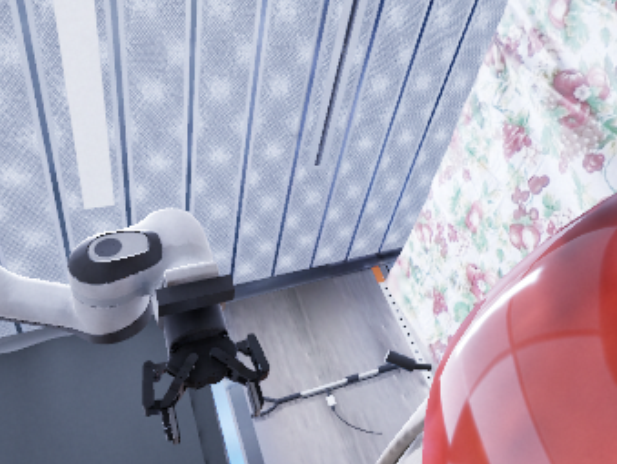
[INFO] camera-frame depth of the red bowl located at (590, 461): 0.068 metres
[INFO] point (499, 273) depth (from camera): 1.241 metres
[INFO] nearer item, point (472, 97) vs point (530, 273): Point (530, 273)
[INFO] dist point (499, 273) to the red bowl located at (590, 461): 1.251 metres
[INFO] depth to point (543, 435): 0.076 metres
